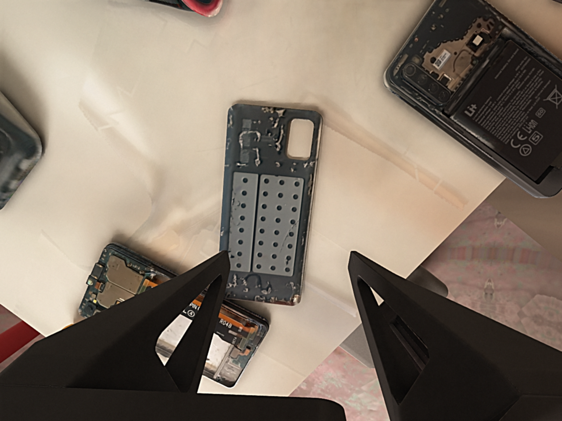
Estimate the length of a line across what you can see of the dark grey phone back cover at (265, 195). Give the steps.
Actual size: about 16.0 cm
Edge pixels: (254, 301), (276, 107)
Apparent size = sqrt((276 - 254)^2 + (301 - 107)^2) = 195 px
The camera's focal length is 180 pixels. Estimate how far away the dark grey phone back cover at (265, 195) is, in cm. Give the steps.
Depth = focal length * actual size / apparent size = 180 * 16.0 / 195 = 14.8 cm
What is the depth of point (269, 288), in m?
0.155
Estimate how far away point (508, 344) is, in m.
0.040
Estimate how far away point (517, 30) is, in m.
0.121
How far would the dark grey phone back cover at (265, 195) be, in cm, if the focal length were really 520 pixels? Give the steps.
Depth = focal length * actual size / apparent size = 520 * 16.0 / 195 = 42.7 cm
